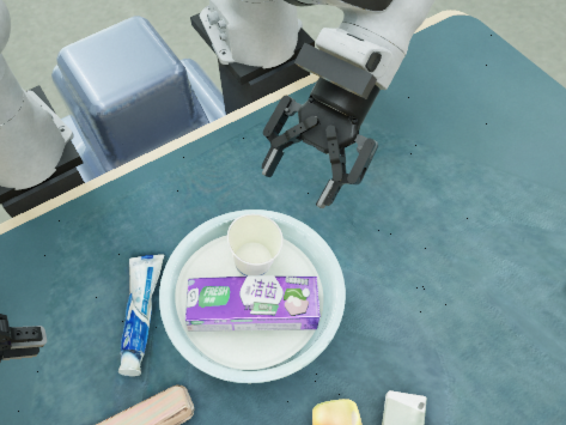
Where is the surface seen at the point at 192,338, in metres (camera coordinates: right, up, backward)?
(-0.122, -0.169, -0.762)

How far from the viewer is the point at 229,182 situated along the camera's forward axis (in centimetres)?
98.2

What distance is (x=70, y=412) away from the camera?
788 millimetres

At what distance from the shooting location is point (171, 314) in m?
0.765

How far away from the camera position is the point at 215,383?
808mm

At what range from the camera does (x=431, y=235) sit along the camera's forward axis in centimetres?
92.6

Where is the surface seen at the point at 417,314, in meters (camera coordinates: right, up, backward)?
(0.199, -0.151, -0.858)

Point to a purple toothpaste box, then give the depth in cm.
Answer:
(256, 310), 74.5 cm

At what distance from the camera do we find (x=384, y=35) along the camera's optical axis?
665mm

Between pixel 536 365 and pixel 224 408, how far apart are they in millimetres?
442

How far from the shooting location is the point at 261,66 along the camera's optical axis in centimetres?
109.3

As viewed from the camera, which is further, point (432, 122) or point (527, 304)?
point (432, 122)

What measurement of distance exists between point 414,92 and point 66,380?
774mm

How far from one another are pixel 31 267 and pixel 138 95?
374 millimetres

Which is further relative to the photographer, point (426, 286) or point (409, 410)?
point (426, 286)

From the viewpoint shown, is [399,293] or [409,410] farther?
[399,293]

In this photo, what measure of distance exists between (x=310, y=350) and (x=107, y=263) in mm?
372

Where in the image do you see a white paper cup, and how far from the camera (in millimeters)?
[265, 244], 828 millimeters

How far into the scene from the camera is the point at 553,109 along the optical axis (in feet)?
3.458
